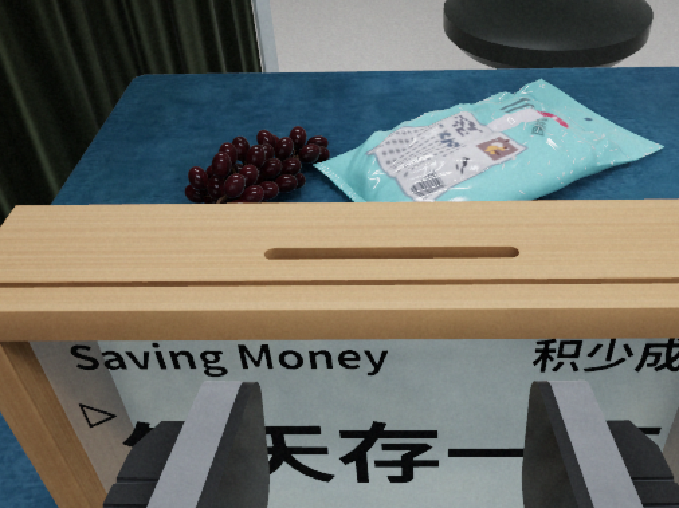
The point at <631, 201> is on the left or the right of the end effector? Right.
How far must I translate sideways so my jaws align with the point at <576, 211>? Right by 5.2 centimeters.
how much further forward from fingertips to the point at <576, 211> 11.8 centimeters.
